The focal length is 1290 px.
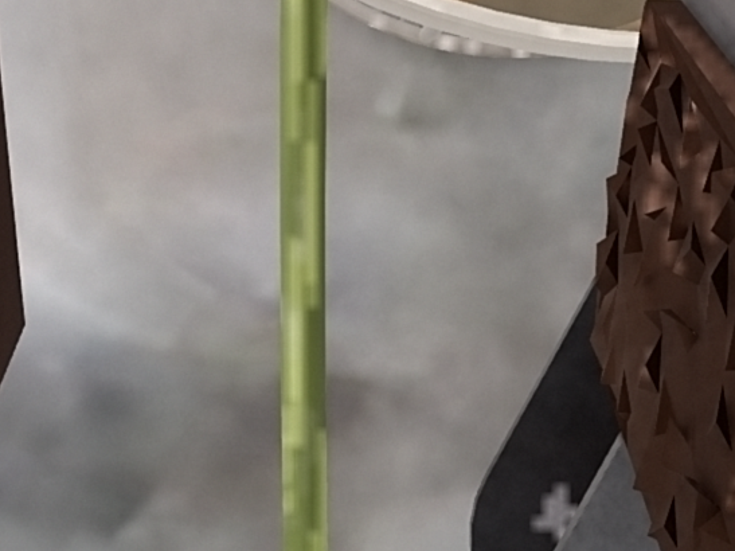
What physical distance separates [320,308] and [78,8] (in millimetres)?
831

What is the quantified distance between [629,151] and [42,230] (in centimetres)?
86.4

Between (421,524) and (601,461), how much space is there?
20.1cm

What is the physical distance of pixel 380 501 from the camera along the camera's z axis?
0.925 metres

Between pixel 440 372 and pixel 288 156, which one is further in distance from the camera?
pixel 440 372

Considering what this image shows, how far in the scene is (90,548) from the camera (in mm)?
919

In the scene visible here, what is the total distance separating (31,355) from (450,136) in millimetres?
336

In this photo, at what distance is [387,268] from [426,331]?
0.174 feet

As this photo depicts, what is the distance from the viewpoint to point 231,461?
36.23 inches

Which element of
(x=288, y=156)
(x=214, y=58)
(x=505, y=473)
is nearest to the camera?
(x=288, y=156)

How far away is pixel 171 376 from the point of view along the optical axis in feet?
3.008

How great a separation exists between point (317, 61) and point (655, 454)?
2.21 inches

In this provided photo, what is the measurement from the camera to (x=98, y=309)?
913mm

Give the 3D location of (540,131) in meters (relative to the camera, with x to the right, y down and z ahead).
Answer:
(0.122, -0.102, 0.919)

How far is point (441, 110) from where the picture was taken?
91.6 centimetres

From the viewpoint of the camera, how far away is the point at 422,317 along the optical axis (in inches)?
36.25

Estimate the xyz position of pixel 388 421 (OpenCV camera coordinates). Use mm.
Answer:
(15, 104, 923)

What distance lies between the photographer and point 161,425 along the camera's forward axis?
0.918 metres

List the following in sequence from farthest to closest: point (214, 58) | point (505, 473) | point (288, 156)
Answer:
1. point (214, 58)
2. point (505, 473)
3. point (288, 156)

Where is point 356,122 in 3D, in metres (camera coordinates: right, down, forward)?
(-0.008, -0.108, 0.914)

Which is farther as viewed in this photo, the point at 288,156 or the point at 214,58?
the point at 214,58

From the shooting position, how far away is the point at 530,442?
30.07 inches

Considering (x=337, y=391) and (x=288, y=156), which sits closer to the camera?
(x=288, y=156)
